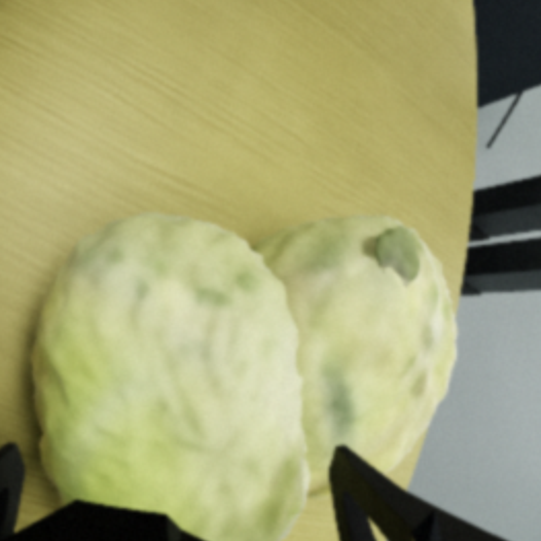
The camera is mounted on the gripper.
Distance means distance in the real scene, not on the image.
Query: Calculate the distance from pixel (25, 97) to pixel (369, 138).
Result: Approx. 22.5cm.
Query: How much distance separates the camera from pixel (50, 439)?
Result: Approx. 12.4cm.
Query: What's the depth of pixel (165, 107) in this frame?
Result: Approx. 21.8cm.
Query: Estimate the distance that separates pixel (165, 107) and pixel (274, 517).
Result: Approx. 19.6cm.
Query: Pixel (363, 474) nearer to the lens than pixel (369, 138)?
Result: Yes.
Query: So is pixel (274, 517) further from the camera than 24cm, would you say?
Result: No.
